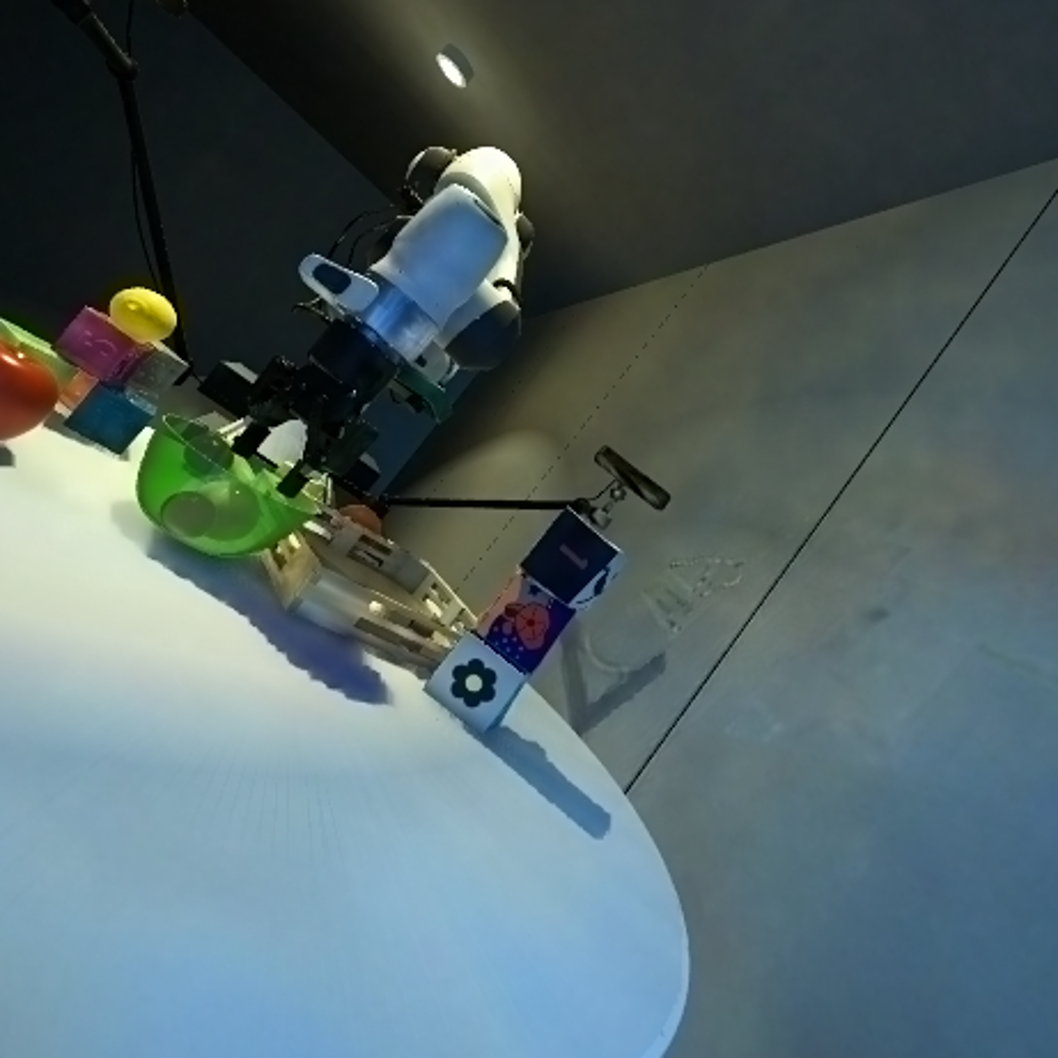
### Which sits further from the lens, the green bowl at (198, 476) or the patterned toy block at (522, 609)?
The patterned toy block

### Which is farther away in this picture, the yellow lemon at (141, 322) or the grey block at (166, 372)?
The grey block

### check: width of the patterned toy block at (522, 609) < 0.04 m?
Nope

